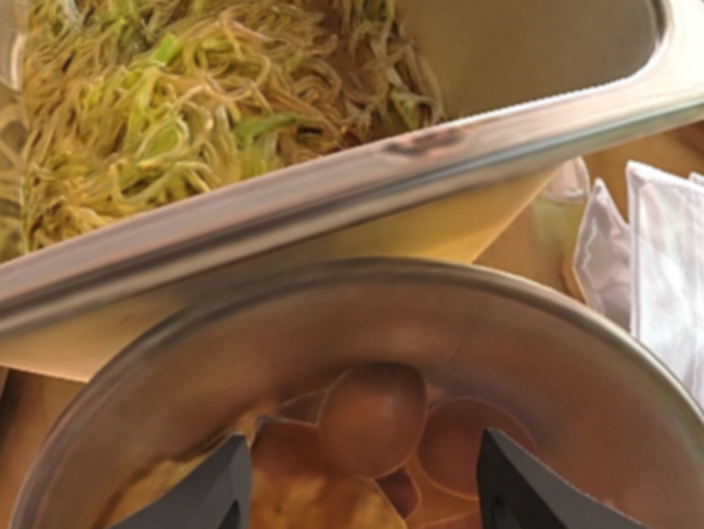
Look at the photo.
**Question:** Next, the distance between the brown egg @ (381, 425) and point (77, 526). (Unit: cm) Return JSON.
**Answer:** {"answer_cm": 10.1}

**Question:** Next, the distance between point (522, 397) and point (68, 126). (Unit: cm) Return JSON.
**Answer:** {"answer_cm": 24.3}

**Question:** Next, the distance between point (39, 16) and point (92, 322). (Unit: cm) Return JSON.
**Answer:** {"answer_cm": 25.5}

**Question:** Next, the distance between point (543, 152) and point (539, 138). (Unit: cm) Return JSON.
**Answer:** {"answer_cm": 0.3}

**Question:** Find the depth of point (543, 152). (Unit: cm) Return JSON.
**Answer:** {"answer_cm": 8.4}

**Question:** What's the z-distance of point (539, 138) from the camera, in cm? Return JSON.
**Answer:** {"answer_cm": 8.5}

